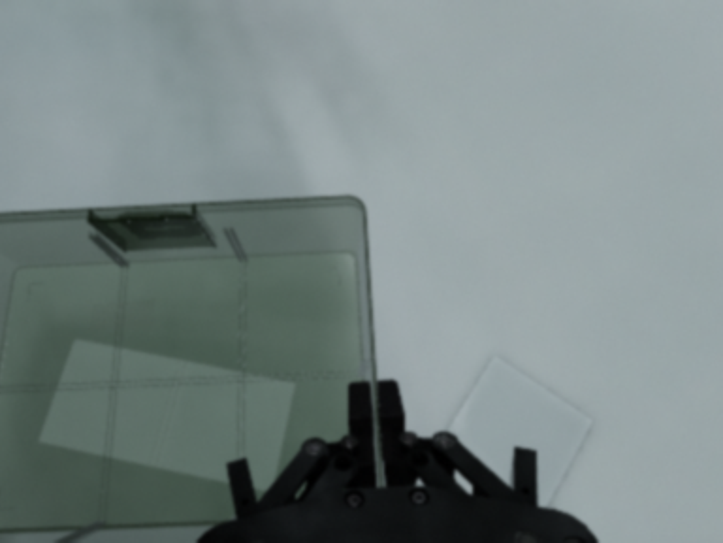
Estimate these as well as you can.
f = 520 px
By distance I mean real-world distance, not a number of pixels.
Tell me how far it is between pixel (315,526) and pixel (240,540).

about 0.7 inches

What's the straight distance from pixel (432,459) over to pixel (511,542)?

about 1.2 inches

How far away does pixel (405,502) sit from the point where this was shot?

about 4.9 inches

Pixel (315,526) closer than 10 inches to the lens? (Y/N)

Y

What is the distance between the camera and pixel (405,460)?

about 5.6 inches

